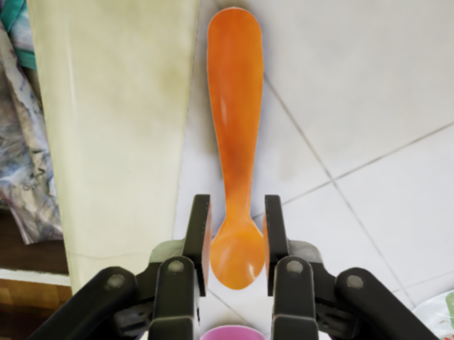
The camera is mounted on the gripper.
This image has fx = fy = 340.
1. Q: lateral offset of the surface at (173, 140) from the end effector's fingertips. (Unit: centimeters) A rough figure will do.
Left: 3 centimetres
2. Say whether the orange spoon at (236, 74) is less than 10 centimetres from the pincer tips. Reply YES or NO.
YES
3. Can you tell me the distance from the gripper's fingers to the surface at (244, 135) in centimeters? A rough figure will do.
3 centimetres
